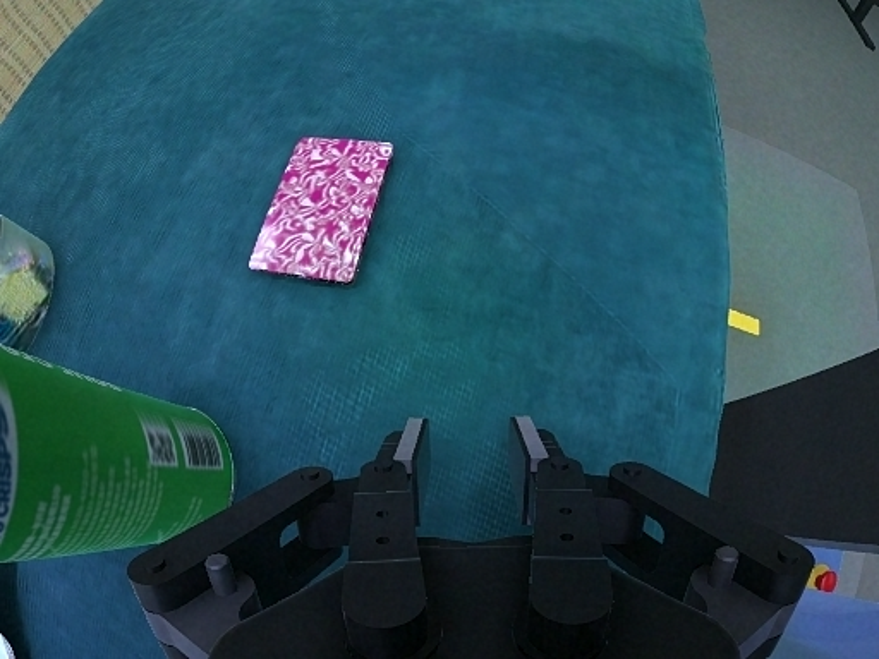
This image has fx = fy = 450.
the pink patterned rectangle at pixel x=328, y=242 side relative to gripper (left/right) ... left
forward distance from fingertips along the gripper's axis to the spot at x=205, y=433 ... 2.1 cm
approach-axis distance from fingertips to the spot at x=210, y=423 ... 3.5 cm
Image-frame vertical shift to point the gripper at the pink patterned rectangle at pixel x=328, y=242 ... up
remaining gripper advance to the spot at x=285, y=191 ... 9.2 cm
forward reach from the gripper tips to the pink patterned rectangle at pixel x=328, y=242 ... 7.7 cm
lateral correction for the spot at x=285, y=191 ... left
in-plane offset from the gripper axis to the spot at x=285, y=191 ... left by 9.9 cm, then up by 10.3 cm
